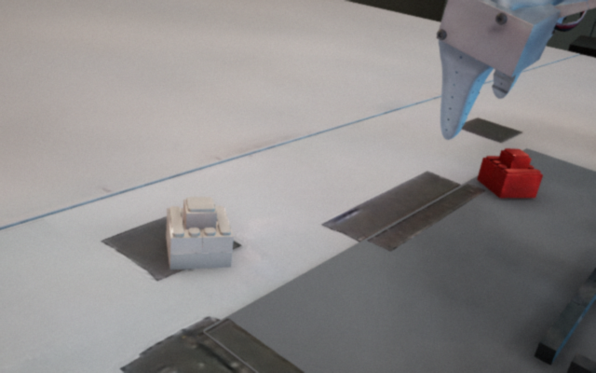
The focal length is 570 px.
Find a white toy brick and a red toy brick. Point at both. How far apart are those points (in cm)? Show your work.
White toy brick: at (195, 228), depth: about 29.2 cm
Red toy brick: at (514, 174), depth: about 41.4 cm
Offset across the image: about 21.3 cm
Depth offset = 41.4 - 29.2 = 12.2 cm
Straight-line distance = sqrt(offset across the image^2 + depth offset^2) = sqrt(21.3^2 + 12.2^2) = 24.5 cm
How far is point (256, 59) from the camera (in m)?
0.740
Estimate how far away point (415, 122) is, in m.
0.578
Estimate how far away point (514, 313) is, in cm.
29.1
